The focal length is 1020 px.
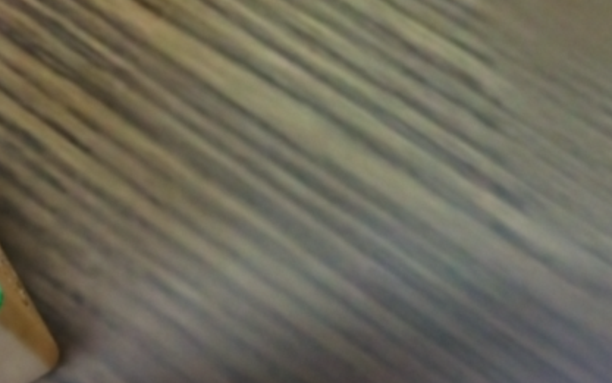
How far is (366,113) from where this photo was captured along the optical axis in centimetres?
13.9

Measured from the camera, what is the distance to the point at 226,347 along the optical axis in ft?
0.42

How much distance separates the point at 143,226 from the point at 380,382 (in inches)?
1.41

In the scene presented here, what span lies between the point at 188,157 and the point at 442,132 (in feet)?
0.11

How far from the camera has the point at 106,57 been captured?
0.14 metres

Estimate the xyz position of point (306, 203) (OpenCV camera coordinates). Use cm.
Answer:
(0.0, 0.1, 13.4)

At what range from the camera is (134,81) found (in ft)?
0.46

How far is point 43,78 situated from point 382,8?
48 mm

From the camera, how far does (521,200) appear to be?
13.5 cm

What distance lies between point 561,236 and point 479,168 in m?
0.01

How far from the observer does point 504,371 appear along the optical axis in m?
0.13

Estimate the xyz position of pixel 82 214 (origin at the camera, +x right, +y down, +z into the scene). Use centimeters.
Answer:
(-2.8, 0.3, 13.3)

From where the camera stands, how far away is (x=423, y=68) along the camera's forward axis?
141 millimetres

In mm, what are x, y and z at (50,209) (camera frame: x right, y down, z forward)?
(-33, 2, 133)

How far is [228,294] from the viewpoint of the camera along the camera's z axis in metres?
0.13

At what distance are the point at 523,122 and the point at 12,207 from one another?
68mm

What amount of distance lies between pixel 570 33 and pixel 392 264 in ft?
0.14

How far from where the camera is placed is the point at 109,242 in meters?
0.13
